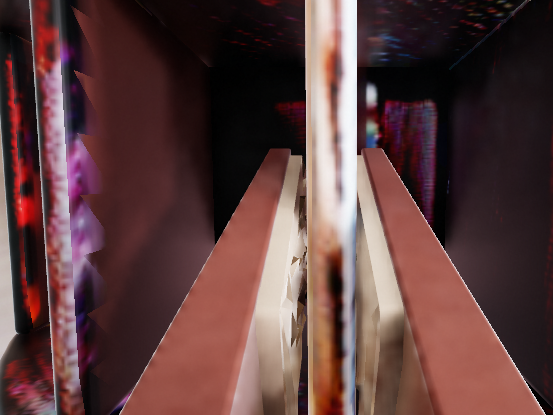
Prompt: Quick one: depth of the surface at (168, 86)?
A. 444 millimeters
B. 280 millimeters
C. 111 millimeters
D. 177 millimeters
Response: C

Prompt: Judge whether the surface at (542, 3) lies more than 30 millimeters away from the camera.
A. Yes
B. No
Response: A

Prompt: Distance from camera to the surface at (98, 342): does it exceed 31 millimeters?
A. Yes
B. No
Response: A

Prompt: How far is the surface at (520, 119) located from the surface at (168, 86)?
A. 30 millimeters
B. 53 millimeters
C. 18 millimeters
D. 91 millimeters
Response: D

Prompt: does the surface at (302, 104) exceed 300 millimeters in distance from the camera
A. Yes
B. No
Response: B

